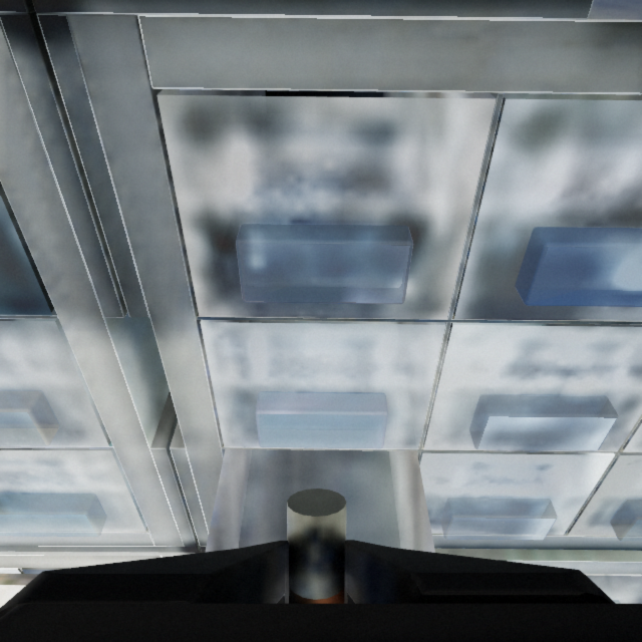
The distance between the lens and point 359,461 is 20.4 centimetres.
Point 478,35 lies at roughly 7.9 centimetres from the camera.
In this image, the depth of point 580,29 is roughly 7.8 centimetres.
